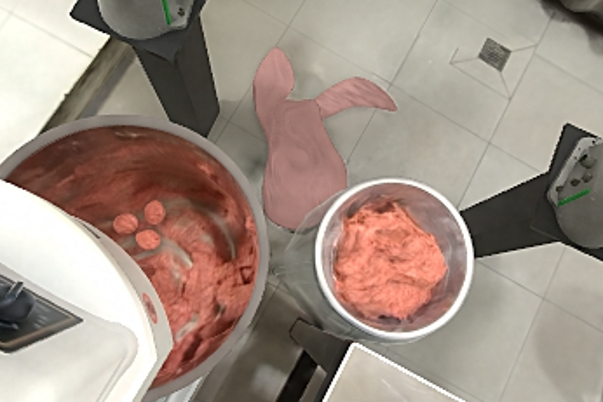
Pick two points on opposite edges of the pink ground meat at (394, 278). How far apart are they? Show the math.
Actual span ~ 27.7 cm
Opposite edges: (394, 184), (394, 332)
Span in pixels = 332 - 184 = 148 px
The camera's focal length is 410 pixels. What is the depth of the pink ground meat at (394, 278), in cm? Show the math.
Depth = focal length * actual span / span in pixels = 410 * 27.7 / 148 = 76.7 cm
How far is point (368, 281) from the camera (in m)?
0.751
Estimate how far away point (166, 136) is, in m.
0.722
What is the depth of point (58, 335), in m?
0.323
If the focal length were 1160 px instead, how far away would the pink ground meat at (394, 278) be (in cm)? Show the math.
Depth = focal length * actual span / span in pixels = 1160 * 27.7 / 148 = 217.1 cm
